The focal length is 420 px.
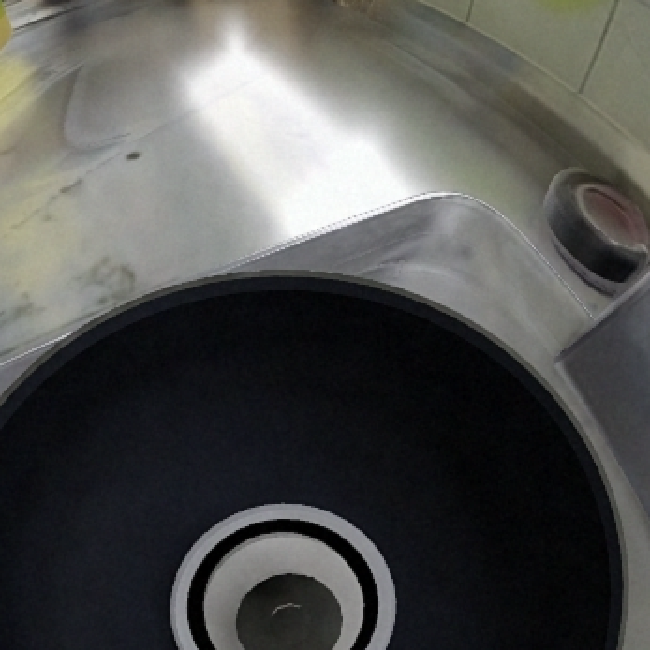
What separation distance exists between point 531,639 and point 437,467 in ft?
0.075

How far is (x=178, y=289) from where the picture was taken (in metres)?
0.036

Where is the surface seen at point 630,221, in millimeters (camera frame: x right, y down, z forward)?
(154, -49, 171)

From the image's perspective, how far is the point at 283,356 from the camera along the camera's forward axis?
4.4 cm

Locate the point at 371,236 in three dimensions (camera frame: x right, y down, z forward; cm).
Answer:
(2.1, -3.8, 18.1)

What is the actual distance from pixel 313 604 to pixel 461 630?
0.019 metres

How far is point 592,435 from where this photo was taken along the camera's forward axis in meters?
0.161

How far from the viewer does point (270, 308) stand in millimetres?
40

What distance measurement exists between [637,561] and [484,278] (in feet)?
0.529

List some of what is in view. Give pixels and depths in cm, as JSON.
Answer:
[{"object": "small round disc", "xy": [594, 221], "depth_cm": 16.5}]

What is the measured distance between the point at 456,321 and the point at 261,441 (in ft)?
0.078

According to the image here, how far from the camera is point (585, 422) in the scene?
16.4 cm

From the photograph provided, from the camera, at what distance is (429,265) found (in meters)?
0.195

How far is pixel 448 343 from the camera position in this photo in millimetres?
40

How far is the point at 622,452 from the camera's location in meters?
0.122
